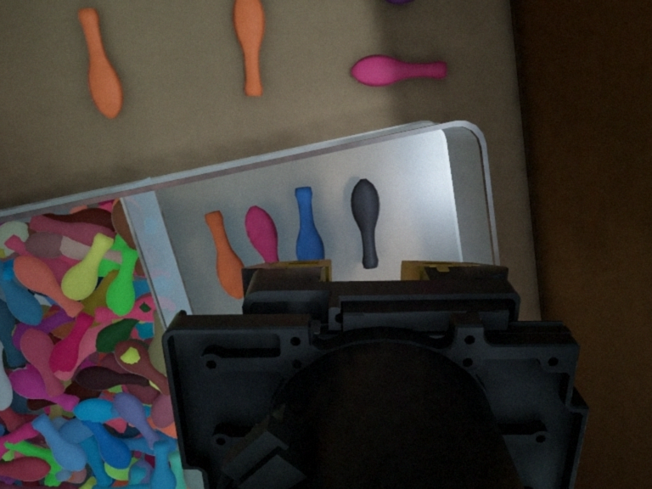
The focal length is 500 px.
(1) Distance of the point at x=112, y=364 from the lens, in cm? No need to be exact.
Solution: 25 cm.
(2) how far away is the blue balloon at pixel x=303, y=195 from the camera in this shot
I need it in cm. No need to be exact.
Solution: 25 cm.
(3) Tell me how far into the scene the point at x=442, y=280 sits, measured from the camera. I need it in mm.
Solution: 130 mm.
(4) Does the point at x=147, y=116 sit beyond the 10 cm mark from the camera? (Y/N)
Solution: Y.
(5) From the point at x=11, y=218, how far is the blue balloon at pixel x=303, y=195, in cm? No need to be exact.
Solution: 12 cm.
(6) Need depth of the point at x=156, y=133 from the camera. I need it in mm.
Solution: 249 mm.
